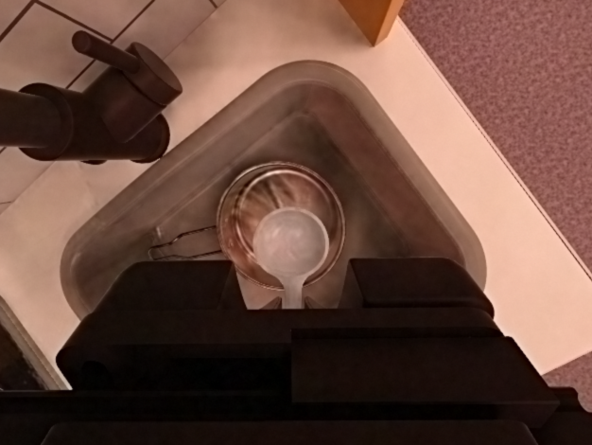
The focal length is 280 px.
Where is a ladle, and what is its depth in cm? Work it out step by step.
Location: (292, 257)
Opposite edges: (253, 238), (317, 269)
Size in the image = √((317 − 253)² + (269 − 238)²) = 71 px
Actual size ≈ 3.9 cm
Distance from the camera = focal length × actual size ÷ size in the image = 280 × 3.9 ÷ 71 = 15.4 cm
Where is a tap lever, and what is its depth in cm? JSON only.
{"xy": [137, 62], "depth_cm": 11.9}
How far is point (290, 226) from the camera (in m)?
0.16
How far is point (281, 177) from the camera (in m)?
0.23
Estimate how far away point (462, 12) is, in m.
0.71
